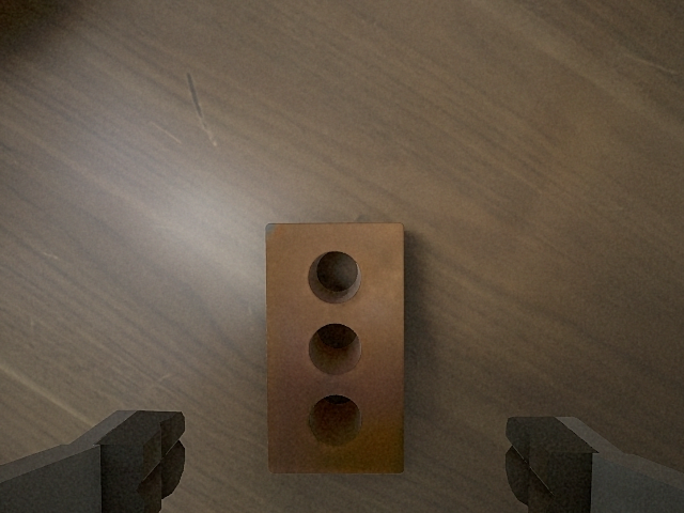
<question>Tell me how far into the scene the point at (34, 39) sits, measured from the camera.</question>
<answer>around 6.9 inches</answer>
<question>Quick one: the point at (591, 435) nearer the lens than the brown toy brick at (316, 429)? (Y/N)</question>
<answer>Y</answer>
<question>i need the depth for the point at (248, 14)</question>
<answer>around 6.8 inches</answer>
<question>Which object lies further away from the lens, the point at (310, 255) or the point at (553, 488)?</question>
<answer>the point at (310, 255)</answer>
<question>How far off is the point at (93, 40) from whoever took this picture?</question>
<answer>around 6.9 inches</answer>
